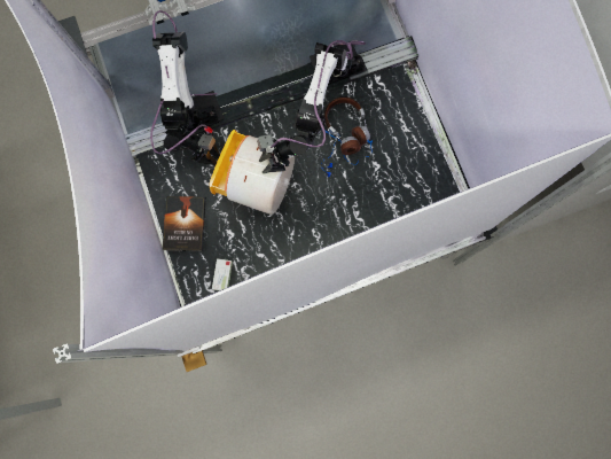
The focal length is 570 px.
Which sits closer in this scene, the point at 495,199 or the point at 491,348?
the point at 495,199

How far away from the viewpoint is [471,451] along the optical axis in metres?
2.661

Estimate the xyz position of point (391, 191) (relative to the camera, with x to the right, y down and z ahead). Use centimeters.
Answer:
(32.4, -14.5, 214.5)

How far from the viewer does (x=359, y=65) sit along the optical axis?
88.35 inches

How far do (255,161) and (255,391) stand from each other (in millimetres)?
1309

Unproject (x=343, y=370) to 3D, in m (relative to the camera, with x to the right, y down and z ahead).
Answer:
(0.183, 0.678, 2.756)

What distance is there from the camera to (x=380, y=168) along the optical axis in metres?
2.164

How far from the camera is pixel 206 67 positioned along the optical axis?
2.273 metres

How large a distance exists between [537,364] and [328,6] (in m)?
1.907

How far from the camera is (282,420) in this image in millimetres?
2719

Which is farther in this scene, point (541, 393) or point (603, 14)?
point (541, 393)

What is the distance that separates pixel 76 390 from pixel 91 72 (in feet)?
5.042

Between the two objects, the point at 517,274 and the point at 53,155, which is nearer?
the point at 517,274

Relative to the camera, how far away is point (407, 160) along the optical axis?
2.167 metres

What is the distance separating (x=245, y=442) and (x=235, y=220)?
1178mm

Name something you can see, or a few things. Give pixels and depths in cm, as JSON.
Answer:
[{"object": "paperback book", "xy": [189, 211], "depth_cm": 213.7}, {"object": "small white box", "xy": [221, 264], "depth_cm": 207.7}, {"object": "brown headphones", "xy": [354, 141], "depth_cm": 211.6}]

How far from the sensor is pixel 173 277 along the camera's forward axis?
2.117 metres

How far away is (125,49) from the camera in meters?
2.299
